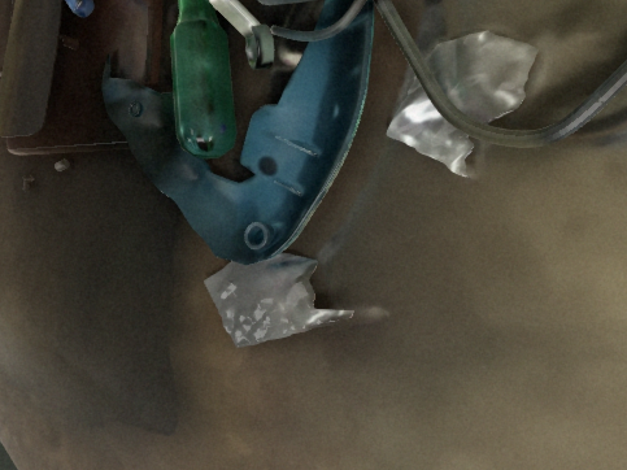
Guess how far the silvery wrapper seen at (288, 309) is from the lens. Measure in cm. 24.3 cm
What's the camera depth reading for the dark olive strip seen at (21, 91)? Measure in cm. 32.4 cm
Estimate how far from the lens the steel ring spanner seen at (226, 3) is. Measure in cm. 24.8 cm
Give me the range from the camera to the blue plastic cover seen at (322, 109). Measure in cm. 24.4 cm
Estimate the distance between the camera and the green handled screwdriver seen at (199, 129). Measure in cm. 24.9 cm
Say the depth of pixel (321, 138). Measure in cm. 24.4 cm
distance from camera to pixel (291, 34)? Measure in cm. 25.1 cm
